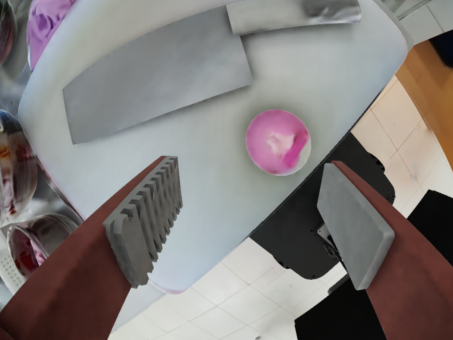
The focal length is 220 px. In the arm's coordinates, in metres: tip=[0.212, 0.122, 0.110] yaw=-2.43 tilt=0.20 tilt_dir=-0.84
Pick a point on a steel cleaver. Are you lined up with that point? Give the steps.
Steel cleaver: at (160, 68)
Going straight down, the gripper lands at: (248, 151)
Gap right in the image ≈ -0.078 m
Gap up in the image ≈ 0.073 m
Image right, in the arm's axes = (cos(yaw), sin(yaw)) = (cos(-2.43), sin(-2.43)) = (-0.757, -0.653)
Image up, in the arm's axes = (-sin(yaw), cos(yaw)) = (0.653, -0.757)
Move = gap right × image right + gap up × image up = -0.078 × (-0.757, -0.653) + 0.073 × (0.653, -0.757) = (0.107, -0.004) m
New position = tip + move = (0.212, 0.122) + (0.107, -0.004) = (0.319, 0.118) m
Length of the move = √(0.107² + (-0.004)²) = 0.107 m
Lined up (within 0.02 m)? 0.107 ≥ 0.02, so no
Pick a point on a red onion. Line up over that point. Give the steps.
Red onion: at (283, 132)
Going straight down, the gripper lands at: (248, 151)
Gap right in the image ≈ 0.021 m
Gap up in the image ≈ 0.018 m
Image right, in the arm's axes = (cos(yaw), sin(yaw)) = (cos(-2.43), sin(-2.43)) = (-0.757, -0.653)
Image up, in the arm's axes = (-sin(yaw), cos(yaw)) = (0.653, -0.757)
Move = gap right × image right + gap up × image up = 0.021 × (-0.757, -0.653) + 0.018 × (0.653, -0.757) = (-0.004, -0.027) m
New position = tip + move = (0.212, 0.122) + (-0.004, -0.027) = (0.208, 0.095) m
Length of the move = √((-0.004)² + (-0.027)²) = 0.027 m
Already lined up (within 0.02 m)? 0.027 ≥ 0.02, so no
